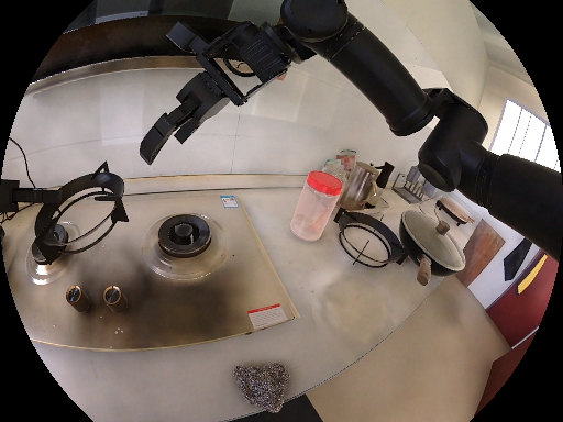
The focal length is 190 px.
**Question:** From where this photo was taken, how far away is the black wok at (405, 239), in meters?
**Answer:** 0.553 m

**Question:** What's the straight distance from the black wok at (405, 239) over to the metal pitcher at (350, 193), in meters?
**Answer:** 0.277 m

**Question:** Looking at this photo, what's the depth of the metal pitcher at (350, 193), in meters?
**Answer:** 0.729 m

**Question:** How far from the camera would you say the grey steel wool scrubber at (269, 384) is, in meters?
**Answer:** 0.200 m

**Question:** Length of the straight line joining the gray kitchen rack at (414, 170) and the wok lid at (441, 240), in meters?
**Answer:** 0.671 m

**Question:** Where along the depth axis is the red lidded plastic jar at (308, 229), counting from the camera, in meters?
**Answer:** 0.526 m

**Question:** What depth does the camera see the wok lid at (441, 240) at, in meters?
**Answer:** 0.497 m

